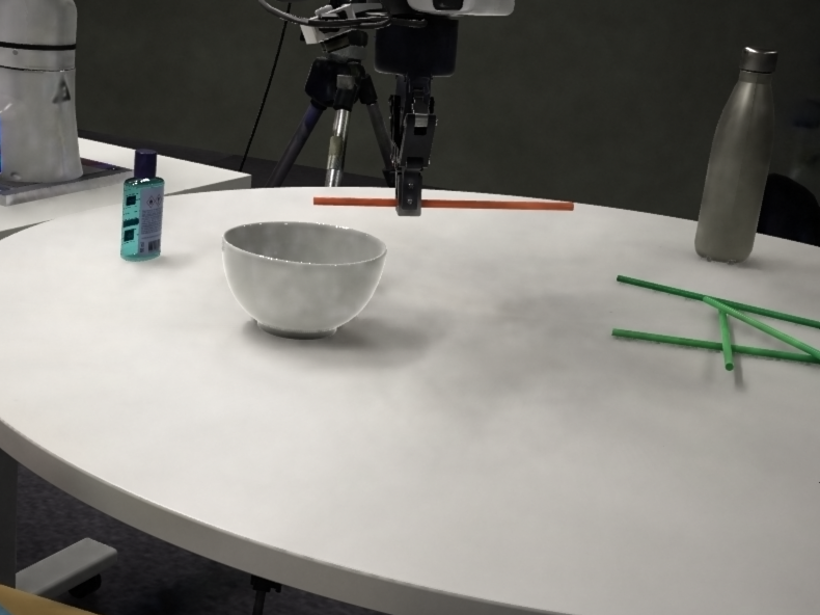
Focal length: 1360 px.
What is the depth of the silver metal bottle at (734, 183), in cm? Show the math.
Actual span ≈ 22.6 cm
Edges: (719, 261), (757, 71)
Apparent span = √((757 − 719)² + (261 − 71)²) = 194 px
Depth = focal length × actual span / apparent span = 1360 × 22.6 / 194 = 158.4 cm
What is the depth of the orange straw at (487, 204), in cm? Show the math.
Actual span ≈ 14.2 cm
Edges: (421, 203), (573, 206)
Apparent span = √((573 − 421)² + (206 − 203)²) = 152 px
Depth = focal length × actual span / apparent span = 1360 × 14.2 / 152 = 127.1 cm
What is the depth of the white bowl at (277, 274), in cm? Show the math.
Actual span ≈ 13.5 cm
Edges: (227, 280), (378, 280)
Apparent span = 378 − 227 = 151 px
Depth = focal length × actual span / apparent span = 1360 × 13.5 / 151 = 121.6 cm
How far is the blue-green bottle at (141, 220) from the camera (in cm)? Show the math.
Actual span ≈ 8.8 cm
Edges: (140, 261), (144, 178)
Apparent span = √((144 − 140)² + (261 − 178)²) = 83 px
Depth = focal length × actual span / apparent span = 1360 × 8.8 / 83 = 144.2 cm
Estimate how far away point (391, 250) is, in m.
1.569
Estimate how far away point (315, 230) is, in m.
1.311
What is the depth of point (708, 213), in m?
1.633
